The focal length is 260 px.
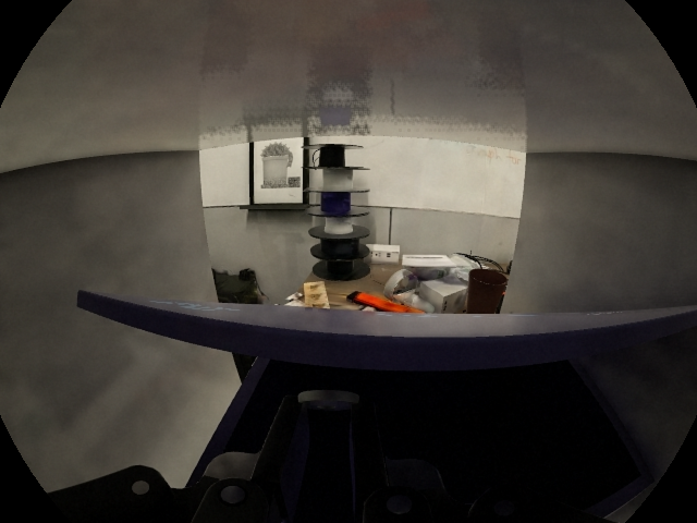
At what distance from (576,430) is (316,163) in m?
1.046

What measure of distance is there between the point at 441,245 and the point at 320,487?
0.993 meters

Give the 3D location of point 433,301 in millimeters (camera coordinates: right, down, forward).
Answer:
(212, 98, 622)

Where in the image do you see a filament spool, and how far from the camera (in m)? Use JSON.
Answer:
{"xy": [350, 230], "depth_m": 0.820}

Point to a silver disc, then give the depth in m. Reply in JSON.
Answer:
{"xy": [325, 402], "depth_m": 0.067}

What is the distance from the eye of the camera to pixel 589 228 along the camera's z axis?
10.2 cm

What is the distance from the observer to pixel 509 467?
12.5 cm

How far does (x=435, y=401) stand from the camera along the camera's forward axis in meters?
0.172

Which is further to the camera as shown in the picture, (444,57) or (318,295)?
(318,295)

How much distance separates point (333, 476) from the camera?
0.137 meters

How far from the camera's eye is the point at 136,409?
0.126m

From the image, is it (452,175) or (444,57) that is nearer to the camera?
(444,57)

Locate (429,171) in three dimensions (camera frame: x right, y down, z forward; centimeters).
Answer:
(30.7, -34.0, 92.2)

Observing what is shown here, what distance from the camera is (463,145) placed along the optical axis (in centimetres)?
86.2

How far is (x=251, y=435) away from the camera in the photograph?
0.092 meters

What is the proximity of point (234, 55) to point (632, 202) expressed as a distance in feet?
0.518

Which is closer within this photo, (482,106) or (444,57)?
(444,57)

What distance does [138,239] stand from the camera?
143 millimetres

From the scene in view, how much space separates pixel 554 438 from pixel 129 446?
11.08 inches
